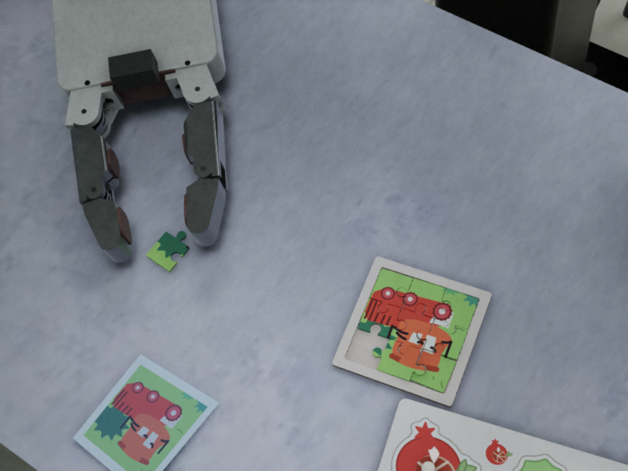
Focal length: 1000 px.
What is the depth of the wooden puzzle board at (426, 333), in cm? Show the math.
Actual span ≈ 10.7 cm
Edges: (354, 308), (472, 350)
Apparent span = √((472 − 354)² + (350 − 308)²) = 125 px
Depth = focal length × actual span ÷ apparent span = 1000 × 10.7 ÷ 125 = 85.6 cm
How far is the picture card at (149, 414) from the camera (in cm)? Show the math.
Actual span ≈ 9.5 cm
Edges: (107, 467), (179, 378)
Apparent span = √((179 − 107)² + (467 − 378)²) = 114 px
Depth = focal length × actual span ÷ apparent span = 1000 × 9.5 ÷ 114 = 83.3 cm
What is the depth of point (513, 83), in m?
0.96
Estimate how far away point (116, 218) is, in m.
0.88
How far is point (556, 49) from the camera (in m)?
1.08
